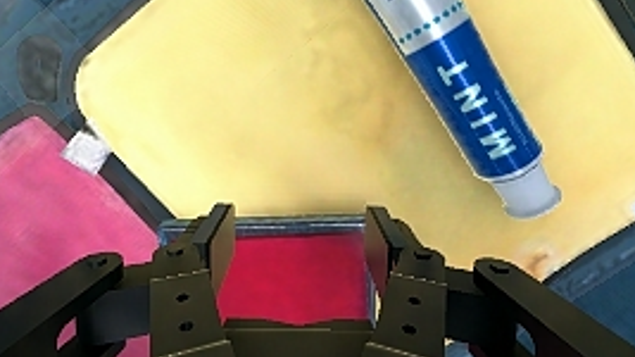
direct distance point x=607, y=312–the toothpaste tube at x=410, y=3: 0.252 metres
the toothpaste tube at x=410, y=3 depth from viewpoint: 0.166 metres
camera range gap point x=34, y=260 over point x=55, y=312: 0.161 metres
